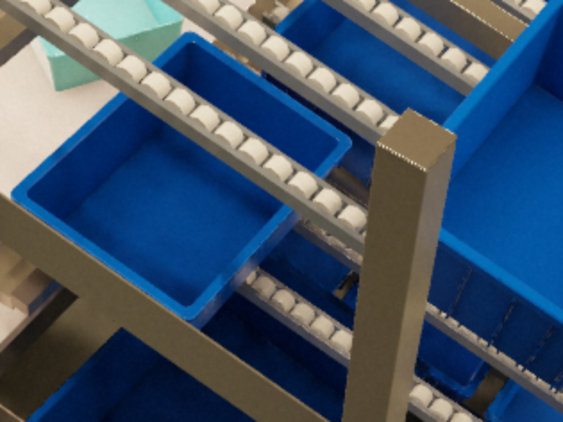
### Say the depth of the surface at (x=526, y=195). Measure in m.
1.85

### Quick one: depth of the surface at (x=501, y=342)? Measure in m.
1.71

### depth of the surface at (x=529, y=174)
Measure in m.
1.86

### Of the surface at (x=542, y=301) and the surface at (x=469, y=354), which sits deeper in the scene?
surface at (x=469, y=354)

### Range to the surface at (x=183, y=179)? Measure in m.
2.37

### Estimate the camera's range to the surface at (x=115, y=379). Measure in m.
2.61

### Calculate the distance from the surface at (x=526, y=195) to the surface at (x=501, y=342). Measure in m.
0.22

